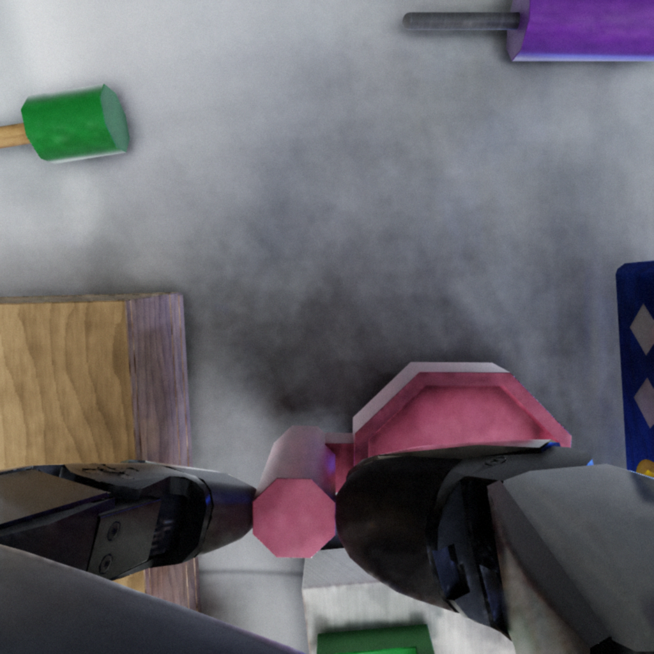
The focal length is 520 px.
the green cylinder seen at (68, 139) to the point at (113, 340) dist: 2.6 inches.
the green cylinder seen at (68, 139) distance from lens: 5.9 inches.
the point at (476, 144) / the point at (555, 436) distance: 3.6 inches.
